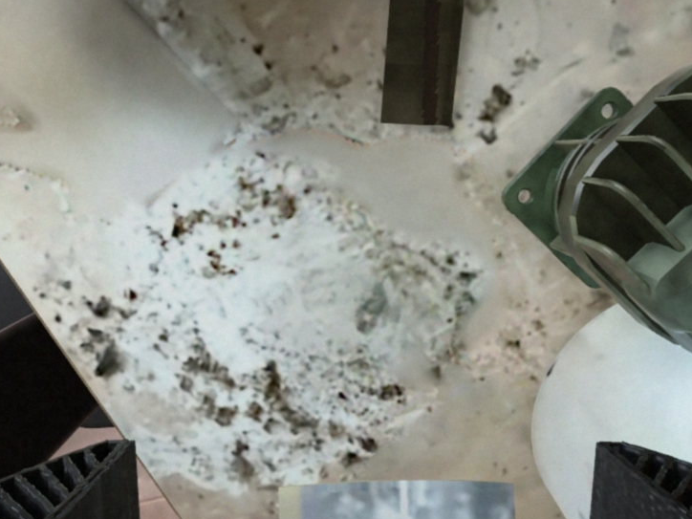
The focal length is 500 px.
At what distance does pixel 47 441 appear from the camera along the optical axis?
546mm

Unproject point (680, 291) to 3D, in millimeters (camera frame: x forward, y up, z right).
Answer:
(160, -10, 107)

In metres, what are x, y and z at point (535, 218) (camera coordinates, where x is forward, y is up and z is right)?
(0.264, 0.022, 0.100)

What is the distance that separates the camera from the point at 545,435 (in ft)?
0.933

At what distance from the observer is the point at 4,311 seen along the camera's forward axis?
892mm

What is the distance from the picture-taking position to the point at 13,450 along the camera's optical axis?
1.646ft

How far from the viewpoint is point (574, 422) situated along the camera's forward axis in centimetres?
25.4

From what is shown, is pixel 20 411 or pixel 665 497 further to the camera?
pixel 20 411

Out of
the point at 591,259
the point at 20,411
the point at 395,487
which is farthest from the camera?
the point at 20,411

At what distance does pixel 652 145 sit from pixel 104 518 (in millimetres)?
179

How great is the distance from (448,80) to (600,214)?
0.366ft

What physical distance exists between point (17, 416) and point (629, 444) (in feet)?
1.973

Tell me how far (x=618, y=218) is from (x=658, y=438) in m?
0.094

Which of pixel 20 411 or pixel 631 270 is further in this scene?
pixel 20 411

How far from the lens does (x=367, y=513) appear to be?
0.161 metres

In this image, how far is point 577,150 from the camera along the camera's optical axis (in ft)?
0.745

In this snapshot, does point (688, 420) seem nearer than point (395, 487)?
No

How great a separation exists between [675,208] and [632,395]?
9.2 centimetres

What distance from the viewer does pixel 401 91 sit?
0.264m

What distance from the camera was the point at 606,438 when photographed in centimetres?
22.7

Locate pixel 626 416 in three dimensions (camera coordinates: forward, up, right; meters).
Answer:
(0.222, -0.070, 0.125)

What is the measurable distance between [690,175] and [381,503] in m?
0.143

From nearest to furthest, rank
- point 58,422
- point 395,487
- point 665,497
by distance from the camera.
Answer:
point 665,497 → point 395,487 → point 58,422
